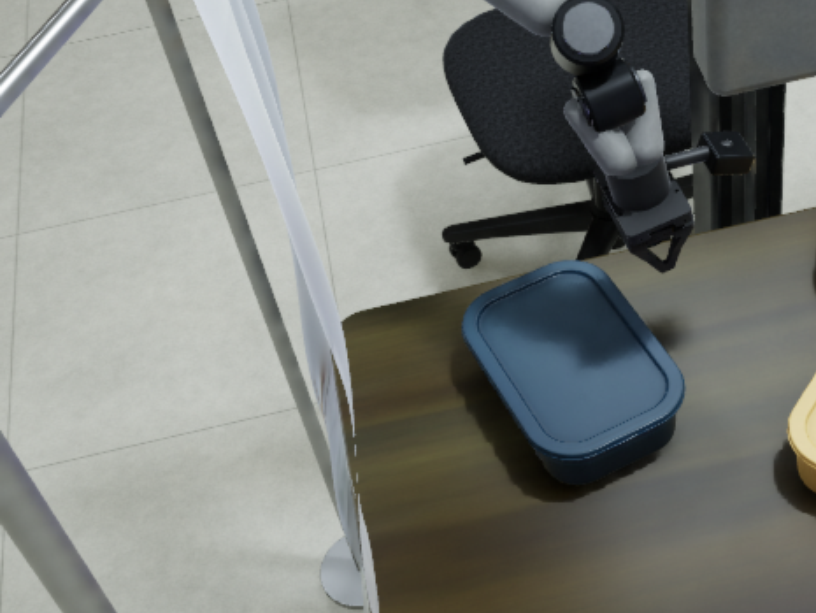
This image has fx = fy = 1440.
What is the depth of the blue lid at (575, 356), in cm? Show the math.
Actual size ≈ 17.2 cm
Endpoints: (503, 402), (639, 316)
Size in the image = √((639 − 503)² + (402 − 316)²) = 161 px
Distance from the camera = focal length × actual size / size in the image = 1440 × 17.2 / 161 = 153.8 cm
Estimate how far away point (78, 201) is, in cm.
291.2
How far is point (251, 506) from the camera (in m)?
2.377
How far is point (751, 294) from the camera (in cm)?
160.3
